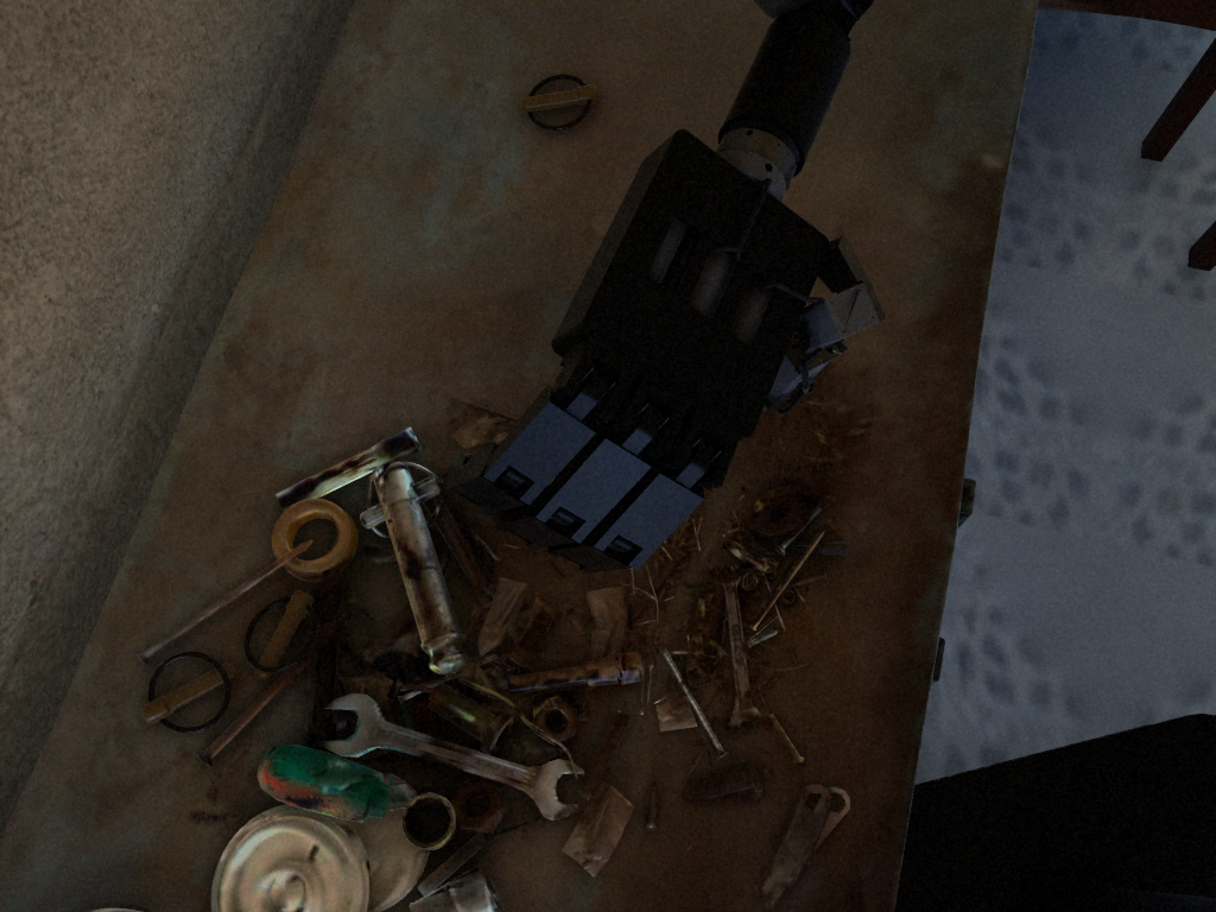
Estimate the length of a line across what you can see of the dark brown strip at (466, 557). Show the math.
True span ≈ 5.9 cm
Edge pixels: (438, 510), (485, 588)
Apparent span = sqrt((485 - 438)^2 + (588 - 510)^2) = 91 px
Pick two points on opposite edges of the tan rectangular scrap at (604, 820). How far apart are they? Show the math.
True span ≈ 4.5 cm
Edge pixels: (579, 864), (620, 793)
Apparent span = sqrt((620 - 579)^2 + (864 - 793)^2) = 82 px
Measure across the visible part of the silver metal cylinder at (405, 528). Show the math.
True span ≈ 12.1 cm
Edge pixels: (395, 460), (423, 650)
Apparent span = sqrt((423 - 395)^2 + (650 - 460)^2) = 192 px
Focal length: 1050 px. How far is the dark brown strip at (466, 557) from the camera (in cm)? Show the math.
Depth = focal length * true span / apparent span = 1050 * 5.9 / 91 = 68.1 cm
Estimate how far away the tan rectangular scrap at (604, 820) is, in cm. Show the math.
Depth = focal length * true span / apparent span = 1050 * 4.5 / 82 = 57.6 cm
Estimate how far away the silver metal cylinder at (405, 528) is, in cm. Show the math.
Depth = focal length * true span / apparent span = 1050 * 12.1 / 192 = 66.2 cm
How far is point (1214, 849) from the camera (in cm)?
152.3
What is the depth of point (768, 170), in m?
0.56
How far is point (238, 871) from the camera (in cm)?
59.8
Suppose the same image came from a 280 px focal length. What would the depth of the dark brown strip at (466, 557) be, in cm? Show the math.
Depth = focal length * true span / apparent span = 280 * 5.9 / 91 = 18.2 cm
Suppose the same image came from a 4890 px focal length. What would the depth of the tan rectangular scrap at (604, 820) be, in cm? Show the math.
Depth = focal length * true span / apparent span = 4890 * 4.5 / 82 = 268.4 cm
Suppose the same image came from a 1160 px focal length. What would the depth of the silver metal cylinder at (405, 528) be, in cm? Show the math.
Depth = focal length * true span / apparent span = 1160 * 12.1 / 192 = 73.1 cm
